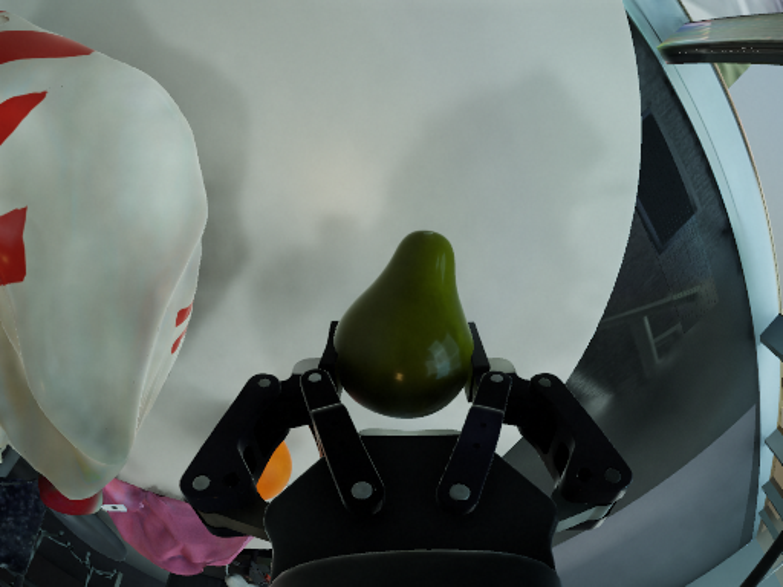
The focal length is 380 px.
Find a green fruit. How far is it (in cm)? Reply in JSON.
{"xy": [404, 344], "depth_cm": 13.8}
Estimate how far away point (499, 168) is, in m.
0.218
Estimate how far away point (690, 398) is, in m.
1.417
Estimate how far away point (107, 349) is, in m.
0.113
